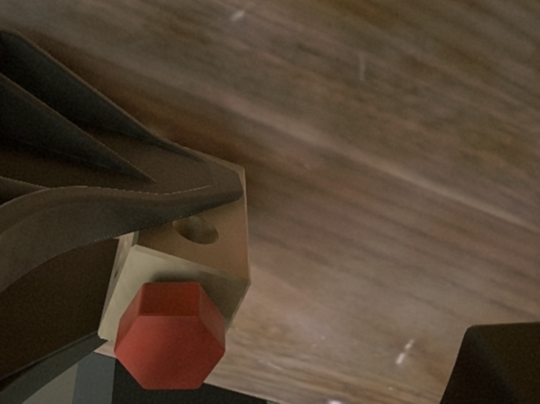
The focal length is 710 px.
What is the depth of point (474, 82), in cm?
21.8
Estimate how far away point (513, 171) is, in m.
0.236
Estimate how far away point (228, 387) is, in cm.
27.5
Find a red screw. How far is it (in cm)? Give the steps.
Position in the image: (158, 316)
Opposite edges: (116, 336), (224, 336)
Size in pixels = 224 − 116 = 108 px
Actual size ≈ 2.4 cm
Distance from the camera = focal length × actual size / size in pixels = 710 × 2.4 / 108 = 15.8 cm
